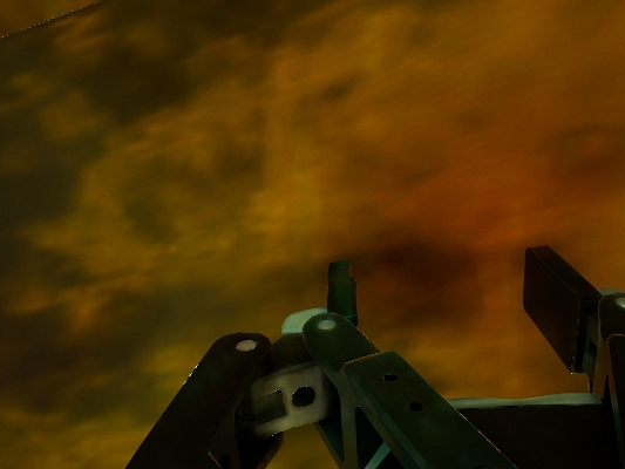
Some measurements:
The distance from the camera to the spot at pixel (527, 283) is 165 millimeters.
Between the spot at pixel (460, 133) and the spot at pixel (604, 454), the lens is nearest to the spot at pixel (604, 454).
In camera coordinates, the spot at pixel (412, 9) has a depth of 222 millimeters.
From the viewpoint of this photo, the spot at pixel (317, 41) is 230 millimeters away.
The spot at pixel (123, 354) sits 243 millimeters from the camera.
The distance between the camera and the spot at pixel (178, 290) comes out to 239 millimeters.
